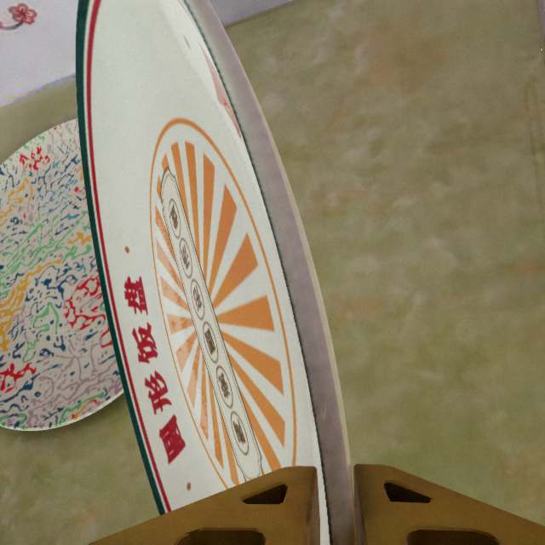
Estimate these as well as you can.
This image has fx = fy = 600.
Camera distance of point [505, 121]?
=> Point [505, 121] lies at roughly 360 millimetres from the camera.
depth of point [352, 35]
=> As far as I can tell, point [352, 35] is 426 millimetres from the camera.
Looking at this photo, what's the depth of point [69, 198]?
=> Relative to the camera, point [69, 198] sits at a depth of 480 millimetres.
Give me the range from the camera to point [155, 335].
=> Point [155, 335] appears at a camera distance of 215 millimetres.
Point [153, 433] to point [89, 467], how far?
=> A straight line from point [153, 433] to point [89, 467] would be 210 millimetres long.
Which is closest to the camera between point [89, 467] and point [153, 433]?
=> Between point [89, 467] and point [153, 433], the lens is nearest to point [153, 433].
